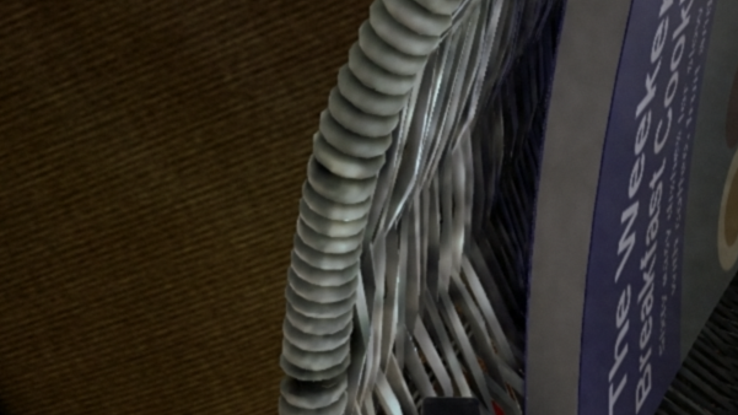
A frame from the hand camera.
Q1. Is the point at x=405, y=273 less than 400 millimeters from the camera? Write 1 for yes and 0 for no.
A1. 1

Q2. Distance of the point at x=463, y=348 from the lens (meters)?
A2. about 0.239 meters

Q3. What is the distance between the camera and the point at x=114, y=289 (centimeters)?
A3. about 50.1 centimeters

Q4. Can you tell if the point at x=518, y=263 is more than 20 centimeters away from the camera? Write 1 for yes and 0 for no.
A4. 1

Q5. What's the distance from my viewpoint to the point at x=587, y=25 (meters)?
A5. about 0.213 meters

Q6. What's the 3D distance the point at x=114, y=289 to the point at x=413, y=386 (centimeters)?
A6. about 29.4 centimeters

